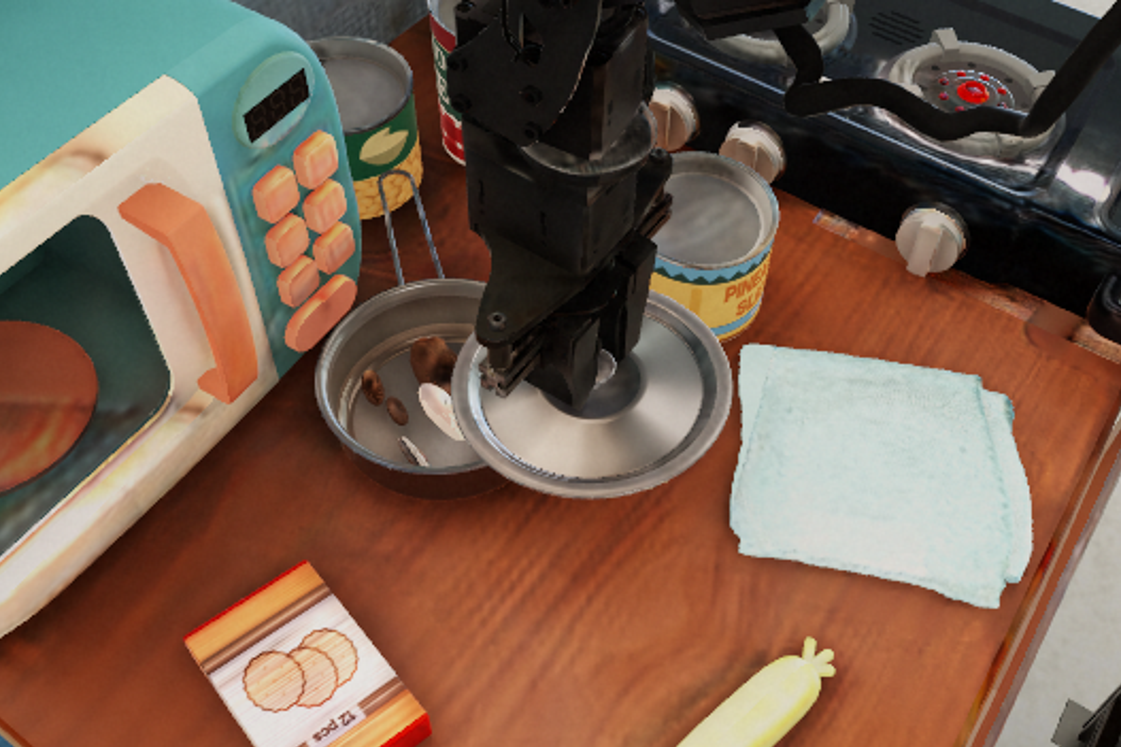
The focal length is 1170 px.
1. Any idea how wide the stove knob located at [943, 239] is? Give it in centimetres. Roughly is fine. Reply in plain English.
The stove knob located at [943, 239] is approximately 3 centimetres in width.
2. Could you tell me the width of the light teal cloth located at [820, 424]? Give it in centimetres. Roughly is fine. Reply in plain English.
To fit around the light teal cloth located at [820, 424], the fingers should spread 12 centimetres.
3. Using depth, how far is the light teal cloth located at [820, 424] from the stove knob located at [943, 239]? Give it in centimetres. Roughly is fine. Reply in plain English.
The real-world distance between the light teal cloth located at [820, 424] and the stove knob located at [943, 239] is approximately 11 centimetres.
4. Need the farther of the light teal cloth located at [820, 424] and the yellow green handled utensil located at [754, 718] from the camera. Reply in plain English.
Given the light teal cloth located at [820, 424] and the yellow green handled utensil located at [754, 718], the farther one from the lens is the light teal cloth.
